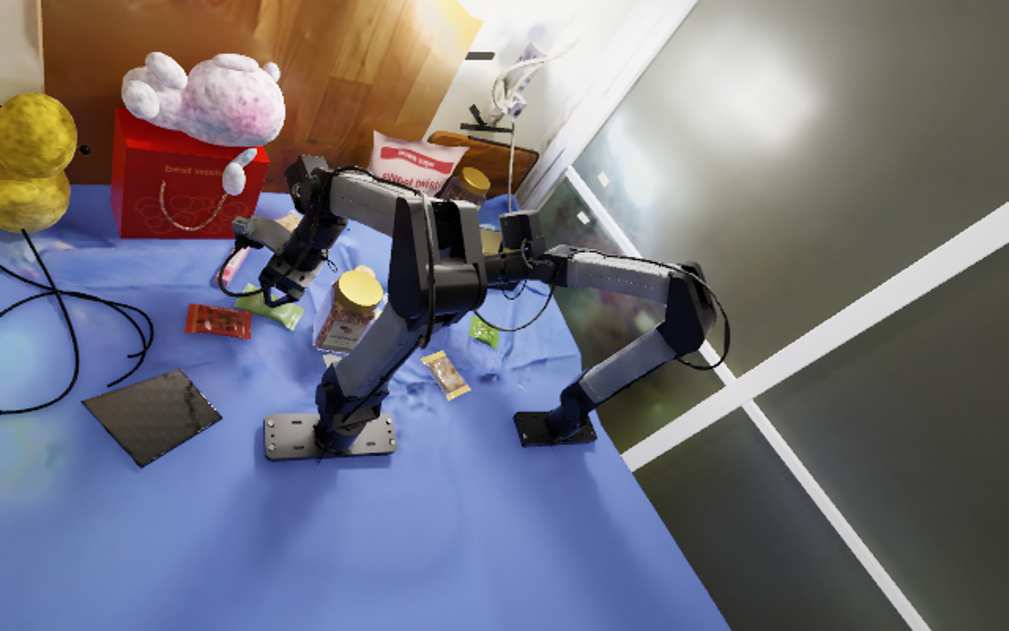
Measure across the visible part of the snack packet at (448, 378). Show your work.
Real size ≈ 9.9 cm
Edges: (431, 355), (460, 395)
Size in the image = √((460 - 431)² + (395 - 355)²) = 49 px
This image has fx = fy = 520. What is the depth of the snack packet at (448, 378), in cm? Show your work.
Depth = focal length × real size / size in the image = 520 × 9.9 / 49 = 105.1 cm
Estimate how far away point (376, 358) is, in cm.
63.8
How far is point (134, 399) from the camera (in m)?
0.69
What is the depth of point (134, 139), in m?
0.73
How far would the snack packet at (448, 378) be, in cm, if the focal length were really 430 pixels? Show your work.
Depth = focal length × real size / size in the image = 430 × 9.9 / 49 = 86.9 cm
